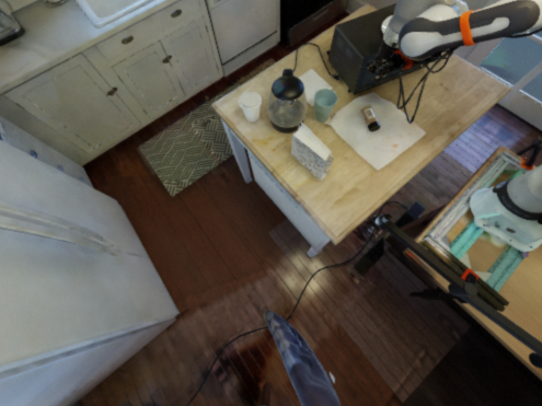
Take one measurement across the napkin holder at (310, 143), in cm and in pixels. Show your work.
Actual size ≈ 14.3 cm
Edge pixels: (296, 131), (328, 159)
Size in the image = sqrt((328 - 296)^2 + (159 - 131)^2) = 43 px
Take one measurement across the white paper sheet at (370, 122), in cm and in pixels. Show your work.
Actual size ≈ 28.7 cm
Edge pixels: (349, 103), (401, 152)
Size in the image = sqrt((401 - 349)^2 + (152 - 103)^2) = 71 px
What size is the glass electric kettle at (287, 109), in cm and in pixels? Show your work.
Actual size ≈ 24.1 cm
Edge pixels: (287, 69), (287, 132)
Size in the image = 132 - 69 = 63 px
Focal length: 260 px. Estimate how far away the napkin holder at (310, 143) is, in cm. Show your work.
Distance = focal length * actual size / size in the image = 260 * 14.3 / 43 = 86.5 cm
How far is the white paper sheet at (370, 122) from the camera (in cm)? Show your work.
Distance = focal length * actual size / size in the image = 260 * 28.7 / 71 = 105.1 cm
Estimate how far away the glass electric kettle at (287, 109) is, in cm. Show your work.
Distance = focal length * actual size / size in the image = 260 * 24.1 / 63 = 99.5 cm
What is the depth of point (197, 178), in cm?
202.8
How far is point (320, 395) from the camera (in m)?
0.615
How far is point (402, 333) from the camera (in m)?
1.512
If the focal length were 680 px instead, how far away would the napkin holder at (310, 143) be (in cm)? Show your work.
Distance = focal length * actual size / size in the image = 680 * 14.3 / 43 = 226.1 cm
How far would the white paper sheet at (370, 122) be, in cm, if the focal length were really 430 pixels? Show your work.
Distance = focal length * actual size / size in the image = 430 * 28.7 / 71 = 173.8 cm
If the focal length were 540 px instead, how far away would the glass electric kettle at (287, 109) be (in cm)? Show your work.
Distance = focal length * actual size / size in the image = 540 * 24.1 / 63 = 206.6 cm
